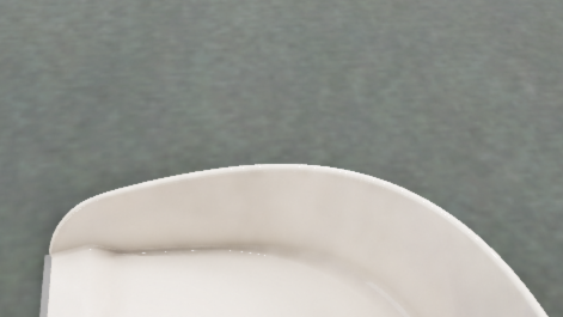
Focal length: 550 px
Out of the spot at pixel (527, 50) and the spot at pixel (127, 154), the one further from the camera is the spot at pixel (527, 50).
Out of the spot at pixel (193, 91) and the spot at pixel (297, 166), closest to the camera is the spot at pixel (297, 166).
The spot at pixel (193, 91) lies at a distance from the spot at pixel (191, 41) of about 3.5 cm.
